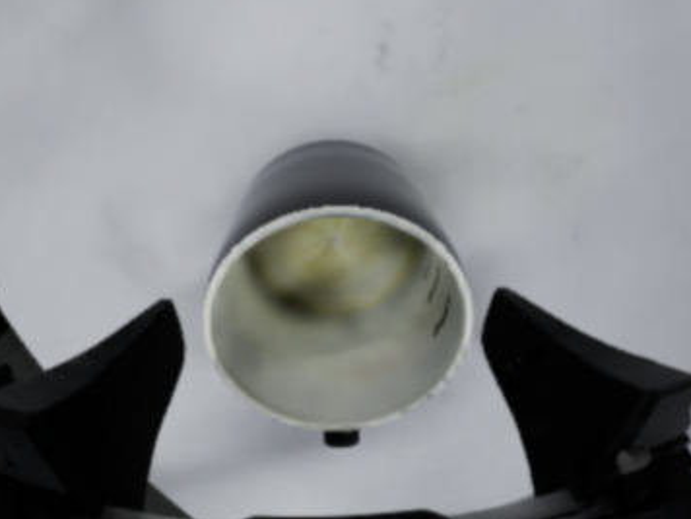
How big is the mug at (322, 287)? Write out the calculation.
Physical size ≈ 10.4 cm
Edge pixels: (256, 173), (399, 417)
Size in pixels = sqrt((399 - 256)^2 + (417 - 173)^2) = 283 px
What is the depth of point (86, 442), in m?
0.062
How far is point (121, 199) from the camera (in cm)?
18.6
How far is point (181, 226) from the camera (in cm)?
19.4
